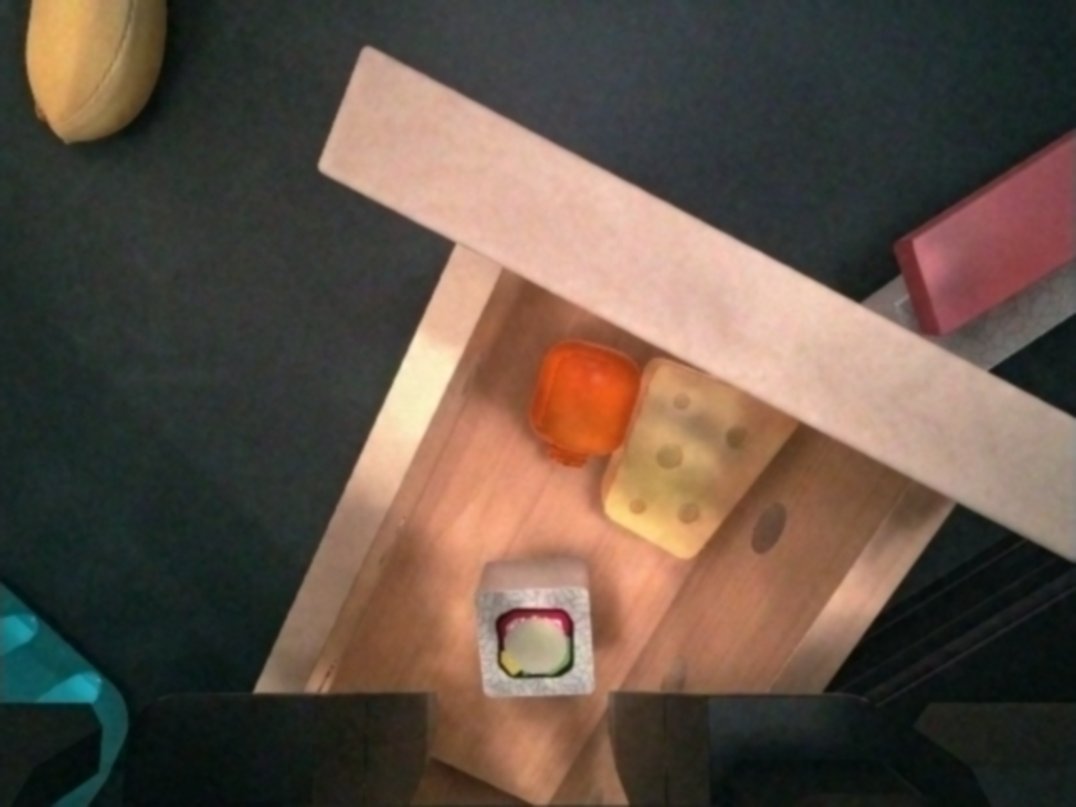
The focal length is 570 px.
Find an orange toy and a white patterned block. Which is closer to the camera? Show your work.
Orange toy: pixel (596, 397), depth: about 15.6 cm
White patterned block: pixel (545, 599), depth: about 17.7 cm
Compare the depths: 15.6 < 17.7
Closer: orange toy
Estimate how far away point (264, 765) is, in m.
0.087
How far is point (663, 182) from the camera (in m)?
0.185
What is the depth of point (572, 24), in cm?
17.8
